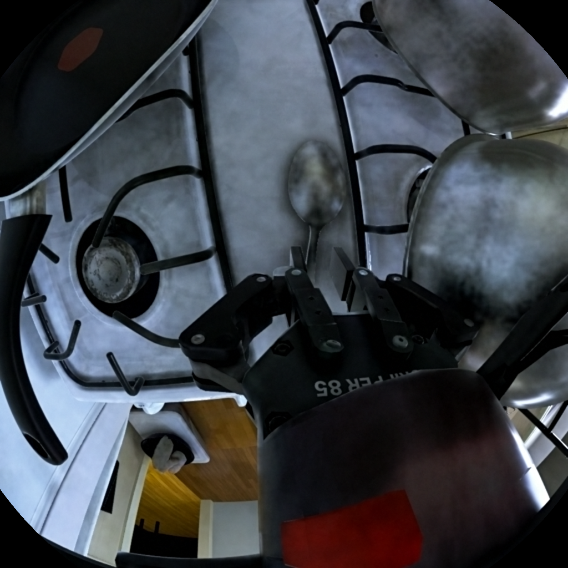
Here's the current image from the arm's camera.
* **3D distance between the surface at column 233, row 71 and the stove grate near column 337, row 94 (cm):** 8.2
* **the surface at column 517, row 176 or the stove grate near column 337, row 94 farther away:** stove grate near column 337, row 94
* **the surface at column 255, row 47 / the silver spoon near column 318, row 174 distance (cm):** 12.6
